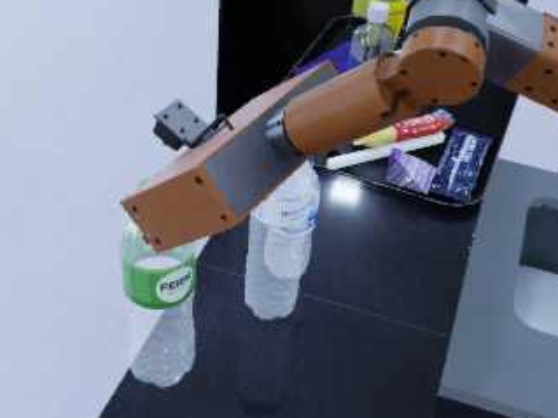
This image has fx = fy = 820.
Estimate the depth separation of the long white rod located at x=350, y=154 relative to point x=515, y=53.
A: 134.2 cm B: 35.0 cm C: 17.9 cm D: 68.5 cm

D

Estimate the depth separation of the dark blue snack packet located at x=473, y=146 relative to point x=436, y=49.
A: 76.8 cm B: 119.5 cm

A

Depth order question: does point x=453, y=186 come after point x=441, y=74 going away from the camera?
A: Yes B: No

A

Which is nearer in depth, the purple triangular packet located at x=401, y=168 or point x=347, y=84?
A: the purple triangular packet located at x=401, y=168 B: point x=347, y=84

B

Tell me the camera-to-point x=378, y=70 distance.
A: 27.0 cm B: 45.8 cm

B

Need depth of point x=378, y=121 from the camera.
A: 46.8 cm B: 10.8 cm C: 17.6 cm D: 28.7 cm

A

